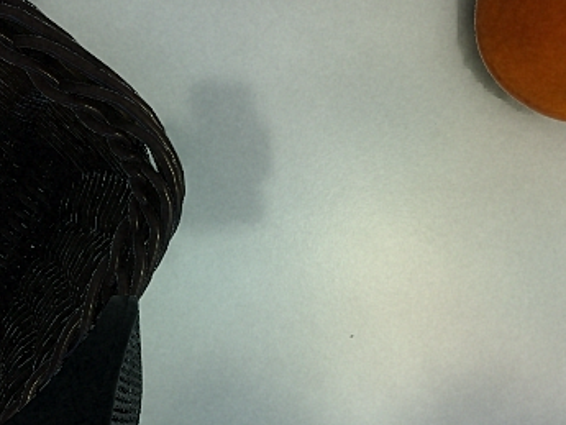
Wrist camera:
The distance between the lens and the spot at 387,309 is 28 cm.
The depth of the spot at 196,366 is 27 cm.
In this image, the depth of the spot at 496,337 is roughly 30 cm.
Seen from the camera, the spot at 458,356 lies at a depth of 29 cm.
Seen from the camera, the spot at 7,274 lies at a depth of 23 cm.
Along the camera's viewing axis, the spot at 455,287 is 29 cm out.
The range from the camera to the spot at 250,347 is 27 cm.
